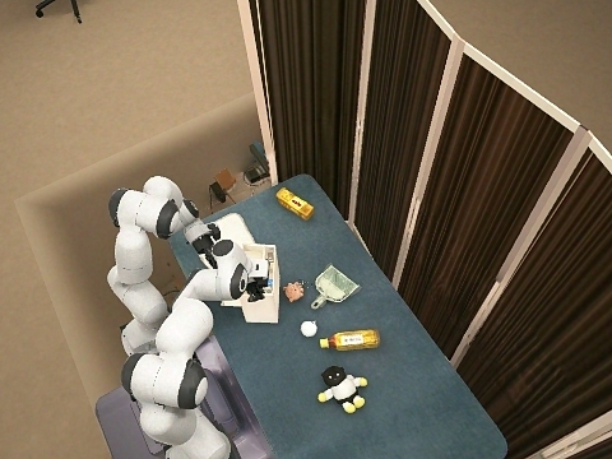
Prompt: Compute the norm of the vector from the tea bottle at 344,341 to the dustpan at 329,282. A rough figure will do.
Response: 0.3 metres.

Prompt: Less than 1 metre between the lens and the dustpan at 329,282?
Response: No.

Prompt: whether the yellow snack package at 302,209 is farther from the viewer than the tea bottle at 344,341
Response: Yes.

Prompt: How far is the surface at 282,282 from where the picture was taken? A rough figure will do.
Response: 2.2 metres.

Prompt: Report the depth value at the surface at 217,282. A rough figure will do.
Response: 1.6 metres.

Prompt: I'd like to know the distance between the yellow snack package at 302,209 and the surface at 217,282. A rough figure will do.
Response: 0.8 metres.

